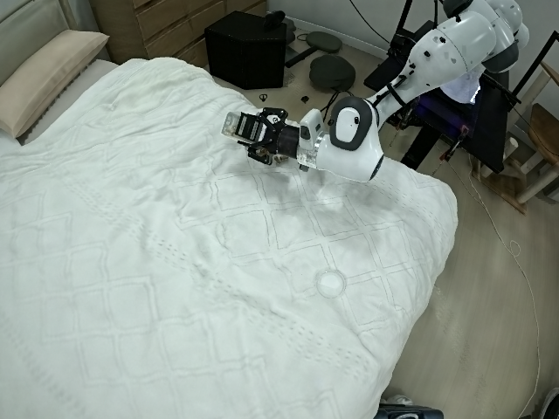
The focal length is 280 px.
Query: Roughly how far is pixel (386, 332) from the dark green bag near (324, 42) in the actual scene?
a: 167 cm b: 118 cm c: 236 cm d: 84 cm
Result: c
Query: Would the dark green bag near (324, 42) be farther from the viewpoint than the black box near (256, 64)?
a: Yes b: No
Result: a
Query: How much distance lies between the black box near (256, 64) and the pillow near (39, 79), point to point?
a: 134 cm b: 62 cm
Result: a
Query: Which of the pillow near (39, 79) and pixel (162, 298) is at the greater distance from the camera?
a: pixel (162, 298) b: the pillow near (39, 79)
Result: b
